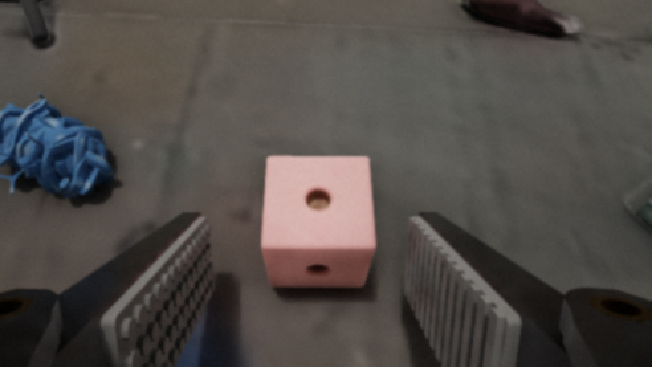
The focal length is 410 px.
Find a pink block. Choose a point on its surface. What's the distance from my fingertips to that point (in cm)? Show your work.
Where the fingertips would meet: pixel (309, 253), depth ≈ 11.2 cm
Pink block: pixel (305, 207), depth ≈ 11.0 cm
Ahead = object depth − fingertip depth = 11.0 − 11.2 = -0.2 cm
Right of the fingertips ≈ -0.1 cm
Down from the fingertips ≈ -1.2 cm
Total distance = √(ahead² + right² + down²) = √((-0.2)² + (-0.1)² + (-1.2)²) = 1.2 cm
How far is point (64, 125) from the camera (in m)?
0.140
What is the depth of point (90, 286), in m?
0.064
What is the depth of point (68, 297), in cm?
6.0
